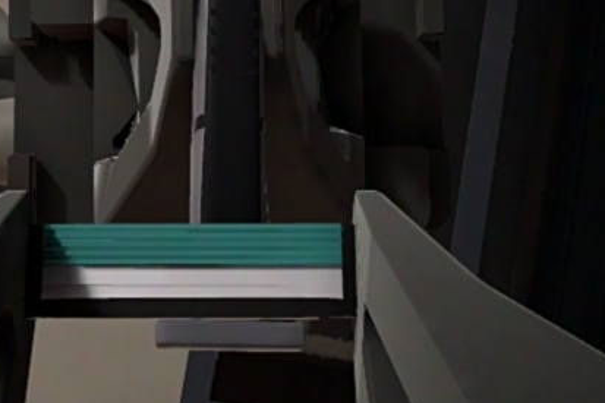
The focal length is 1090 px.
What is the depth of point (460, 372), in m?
0.08
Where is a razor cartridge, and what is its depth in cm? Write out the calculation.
Pixel: (257, 267)
Endpoints: (24, 271), (355, 271)
Size in pixels = 355 − 24 = 331 px
True size ≈ 3.9 cm
Distance from the camera = focal length × true size ÷ size in pixels = 1090 × 3.9 ÷ 331 = 12.8 cm
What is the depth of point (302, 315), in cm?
12.6
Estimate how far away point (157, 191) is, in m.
0.21
